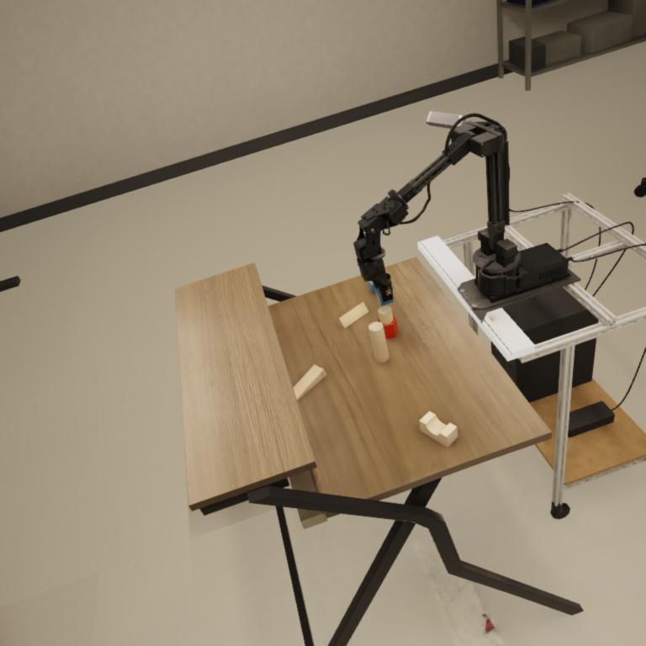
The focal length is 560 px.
In camera coordinates, the tall wooden cylinder @ x=379, y=340 has a depth of 1.143 m.
Of pixel x=216, y=344 and the cream notched block @ x=448, y=431, the one with the larger depth is pixel x=216, y=344.
The scene depth at pixel x=469, y=341 is 1.174 m.
In camera coordinates, the wooden block @ x=301, y=387 has a depth of 1.166 m.
The direct distance between pixel x=469, y=341 and the tall wooden cylinder @ x=379, y=340 works out to 0.194 m.
Ranking pixel x=447, y=358 and pixel x=327, y=479 by depth, the farther comes out as pixel x=447, y=358.
Between pixel x=380, y=561 and pixel x=611, y=469, the nearer to the camera turns out to be pixel x=380, y=561.
The camera sees pixel x=380, y=453 at a depth of 1.005 m.
